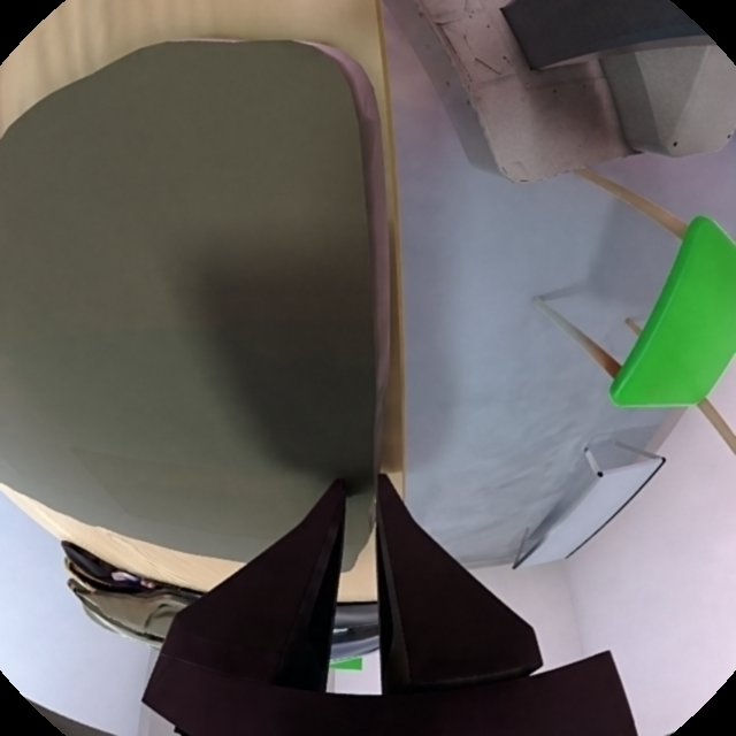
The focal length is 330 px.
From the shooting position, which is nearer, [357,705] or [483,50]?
[357,705]

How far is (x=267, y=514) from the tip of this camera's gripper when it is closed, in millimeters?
47

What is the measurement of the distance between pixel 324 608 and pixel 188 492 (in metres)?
0.08

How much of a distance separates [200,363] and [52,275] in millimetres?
49

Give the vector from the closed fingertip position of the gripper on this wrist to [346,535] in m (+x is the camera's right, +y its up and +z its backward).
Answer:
(-0.007, -0.033, -0.026)

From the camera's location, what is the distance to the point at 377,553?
88 mm

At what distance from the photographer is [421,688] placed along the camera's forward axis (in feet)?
0.10

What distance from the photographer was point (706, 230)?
0.28m

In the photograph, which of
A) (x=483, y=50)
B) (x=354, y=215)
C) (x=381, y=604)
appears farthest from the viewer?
(x=483, y=50)

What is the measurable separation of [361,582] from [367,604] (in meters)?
0.08

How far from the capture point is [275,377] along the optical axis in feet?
0.24

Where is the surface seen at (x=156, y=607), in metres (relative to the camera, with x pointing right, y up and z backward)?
(-0.300, -0.341, -0.310)

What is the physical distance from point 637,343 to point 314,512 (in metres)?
0.62

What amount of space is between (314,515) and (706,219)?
63.5cm

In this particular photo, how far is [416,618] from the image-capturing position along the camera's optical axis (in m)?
0.04

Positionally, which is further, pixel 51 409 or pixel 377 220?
pixel 51 409

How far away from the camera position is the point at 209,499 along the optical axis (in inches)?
4.68

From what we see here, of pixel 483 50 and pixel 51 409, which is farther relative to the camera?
pixel 483 50

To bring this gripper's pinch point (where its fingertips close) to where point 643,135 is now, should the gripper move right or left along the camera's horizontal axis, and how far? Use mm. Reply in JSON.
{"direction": "right", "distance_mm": 455}

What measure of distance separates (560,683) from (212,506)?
5.39 inches

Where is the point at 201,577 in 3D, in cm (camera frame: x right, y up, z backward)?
(-17.6, -22.2, -26.6)

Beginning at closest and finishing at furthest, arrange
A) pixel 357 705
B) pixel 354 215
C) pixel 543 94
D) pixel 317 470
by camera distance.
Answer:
pixel 357 705
pixel 354 215
pixel 317 470
pixel 543 94

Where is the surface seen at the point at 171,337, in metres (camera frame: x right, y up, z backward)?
(-0.045, 0.007, -0.066)

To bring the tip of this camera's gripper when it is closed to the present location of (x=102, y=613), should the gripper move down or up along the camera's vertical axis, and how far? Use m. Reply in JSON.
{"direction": "down", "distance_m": 0.360}

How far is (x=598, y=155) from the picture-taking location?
39.1cm

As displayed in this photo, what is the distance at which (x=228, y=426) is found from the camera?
0.09 meters

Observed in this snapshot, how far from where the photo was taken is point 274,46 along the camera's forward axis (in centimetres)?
3.2
